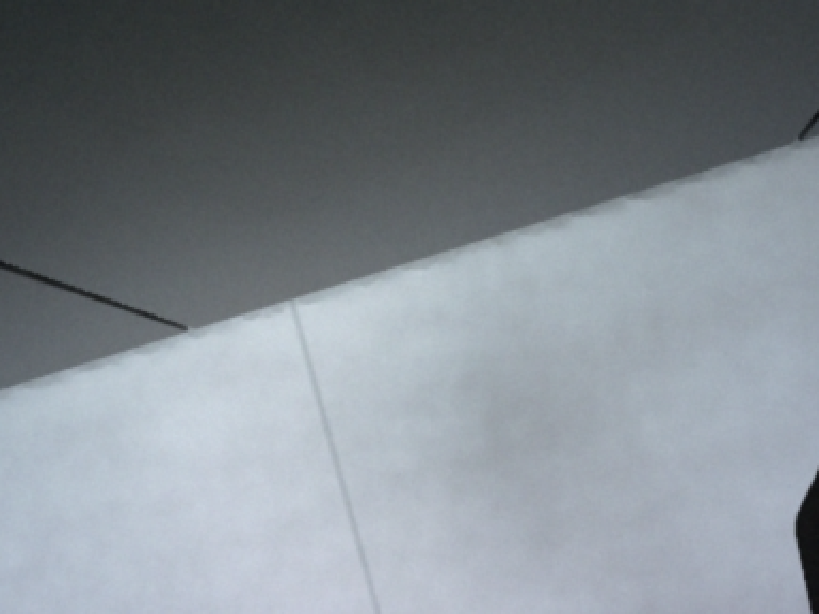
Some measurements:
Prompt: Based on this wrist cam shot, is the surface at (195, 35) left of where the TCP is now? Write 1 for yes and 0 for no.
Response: 1

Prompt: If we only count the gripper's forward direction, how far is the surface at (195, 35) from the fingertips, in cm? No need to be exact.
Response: 24 centimetres

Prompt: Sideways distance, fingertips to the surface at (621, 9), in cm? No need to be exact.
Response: 12 centimetres right

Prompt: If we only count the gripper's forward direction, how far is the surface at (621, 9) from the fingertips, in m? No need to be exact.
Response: 0.31 metres

